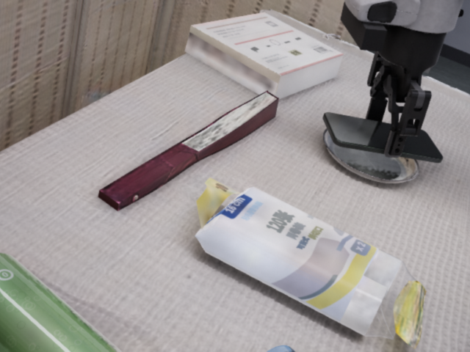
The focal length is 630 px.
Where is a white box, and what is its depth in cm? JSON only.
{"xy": [235, 54], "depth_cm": 91.5}
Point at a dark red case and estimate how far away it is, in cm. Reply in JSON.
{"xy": [156, 173], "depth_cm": 64.2}
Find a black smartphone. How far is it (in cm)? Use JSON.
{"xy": [336, 124], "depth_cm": 80.9}
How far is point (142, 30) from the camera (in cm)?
139.8
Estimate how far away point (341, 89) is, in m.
1.030
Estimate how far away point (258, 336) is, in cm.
51.6
